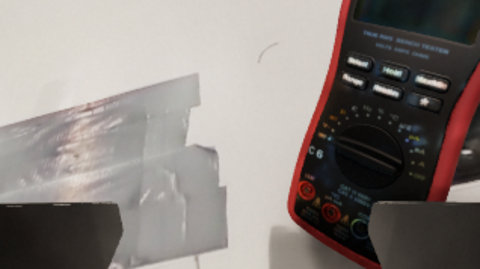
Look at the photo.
pixel (311,160) distance from fingertips (m): 0.105
the red multimeter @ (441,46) sideways correction (m; use signs: + is right): 0.089
the red multimeter along-axis offset from fingertips (m): 0.074
pixel (405,150) L-R distance from jaws (m; positive means right): 0.079
pixel (405,150) approach depth from the jaw tips (m): 0.065
lateral gap from the fingertips to pixel (346,218) (m; use signs: + is right): 0.055
Wrist camera up/down from the tool axis toward the red multimeter: up
